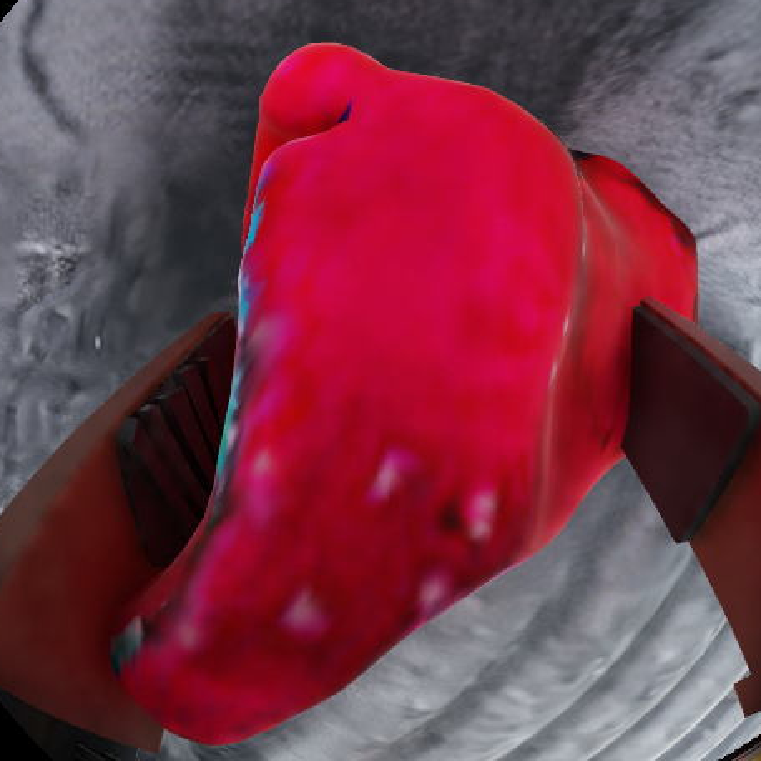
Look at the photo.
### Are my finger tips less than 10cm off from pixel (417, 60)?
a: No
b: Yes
b

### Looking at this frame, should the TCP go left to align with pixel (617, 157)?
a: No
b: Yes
a

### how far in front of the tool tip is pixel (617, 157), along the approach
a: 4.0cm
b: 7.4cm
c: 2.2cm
c

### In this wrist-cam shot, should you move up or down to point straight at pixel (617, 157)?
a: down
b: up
b

